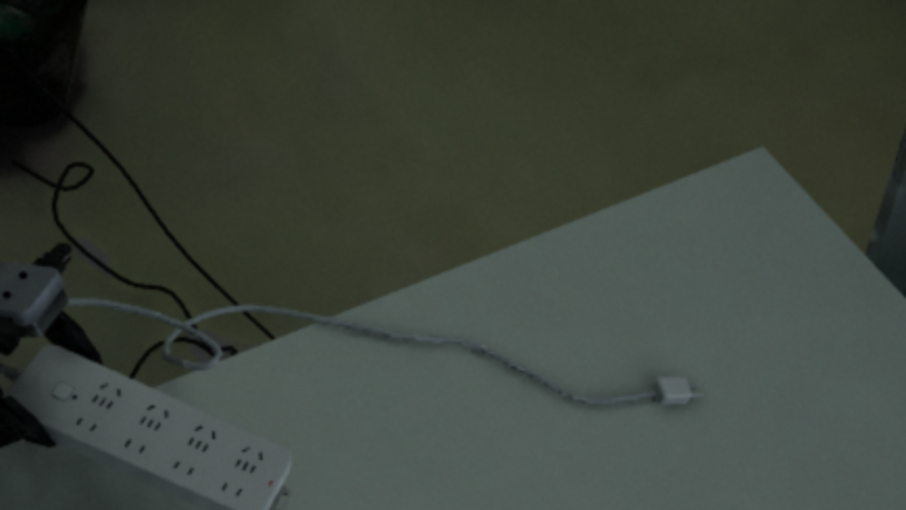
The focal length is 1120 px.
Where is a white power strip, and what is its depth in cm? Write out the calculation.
Position in the image: (105, 413)
Endpoints: (2, 369), (291, 499)
Size in pixels = √((291 − 2)² + (499 − 369)²) = 317 px
Physical size ≈ 23.9 cm
Distance from the camera = focal length × physical size / size in pixels = 1120 × 23.9 / 317 = 84.4 cm
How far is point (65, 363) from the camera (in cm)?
86.0
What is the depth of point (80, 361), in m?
0.864
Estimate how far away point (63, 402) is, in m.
0.842
